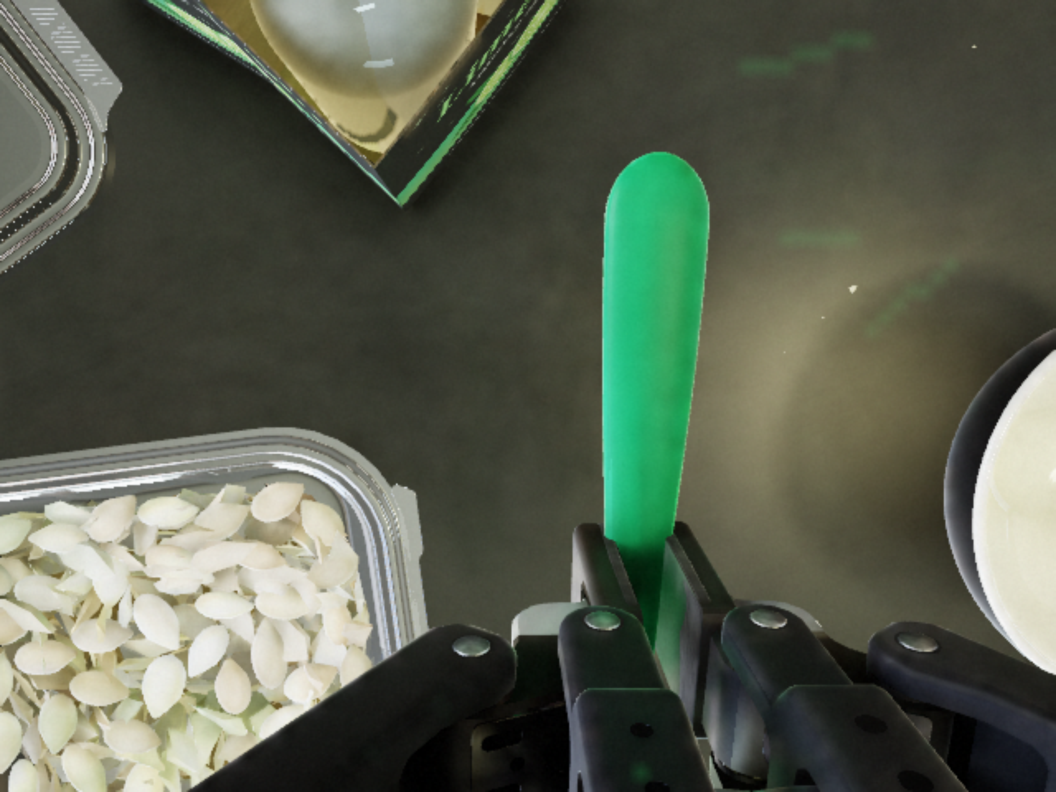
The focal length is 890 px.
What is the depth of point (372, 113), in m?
0.204
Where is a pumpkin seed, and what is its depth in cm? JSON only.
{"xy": [33, 591], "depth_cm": 24.6}
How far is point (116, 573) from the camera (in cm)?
24.9
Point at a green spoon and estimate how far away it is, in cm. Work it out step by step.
Pixel: (634, 400)
Opposite edges: (602, 398), (691, 404)
Size in pixels = sqrt((691 - 602)**2 + (404 - 398)**2) = 89 px
Physical size ~ 1.5 cm
Distance from the camera = focal length * physical size / size in pixels = 890 * 1.5 / 89 = 15.0 cm
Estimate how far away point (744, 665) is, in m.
0.114
